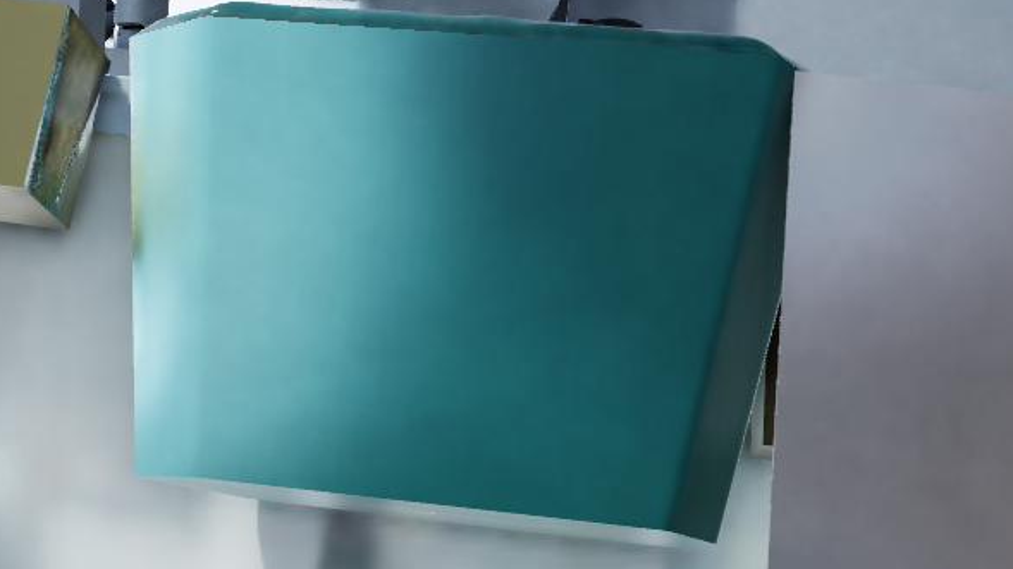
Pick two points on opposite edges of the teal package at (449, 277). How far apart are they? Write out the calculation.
Actual size: about 21.5 cm
Endpoints: (428, 518), (473, 15)
Size in the image = sqrt((473 - 428)^2 + (518 - 15)^2) = 505 px
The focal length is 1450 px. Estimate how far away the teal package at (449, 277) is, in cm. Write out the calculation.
Distance from the camera = focal length * actual size / size in the image = 1450 * 21.5 / 505 = 61.7 cm
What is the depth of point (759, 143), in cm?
59.5
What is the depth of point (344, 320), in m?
0.605
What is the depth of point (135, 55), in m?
0.662
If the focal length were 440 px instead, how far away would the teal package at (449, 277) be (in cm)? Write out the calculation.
Distance from the camera = focal length * actual size / size in the image = 440 * 21.5 / 505 = 18.7 cm
